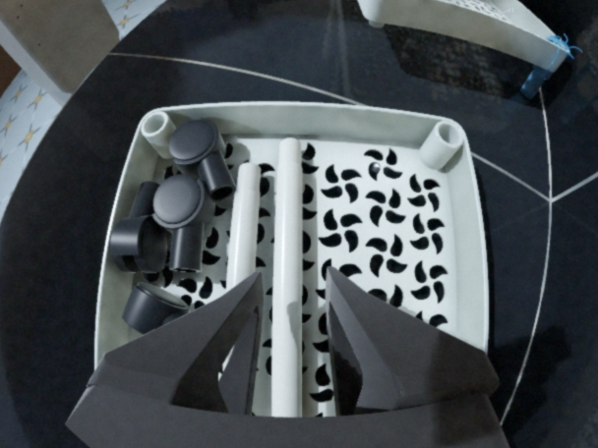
(1) Give me the range from the camera to the spot at pixel <153, 301>. [centimeters]
Solution: roughly 11.5 cm
(2) How much further from the camera does the white perforated tray located at <501, 36> appear to be than the white post located at <282, 398>? [centimeters]
Solution: roughly 3.0 cm
(3) Give me the difference in range between the spot at pixel <235, 229> and the spot at pixel <347, 283>, the first being farther. [centimeters]
Solution: roughly 5.7 cm
(4) Distance between the black castor located at <136, 252> and the white perforated tray located at <501, 36> please
[centimeters]
Solution: roughly 29.1 cm
(5) Distance between the spot at pixel <58, 87> and the white post located at <282, 398> please
[centimeters]
Solution: roughly 63.4 cm
(6) Is the distance from the camera to the black castor located at <136, 252> smaller than the distance from the camera to the spot at pixel <58, 87>?
Solution: yes
(7) Measure the straight-line distance from the spot at pixel <153, 301> to the spot at pixel <347, 283>. [centimeters]
Solution: roughly 9.0 cm
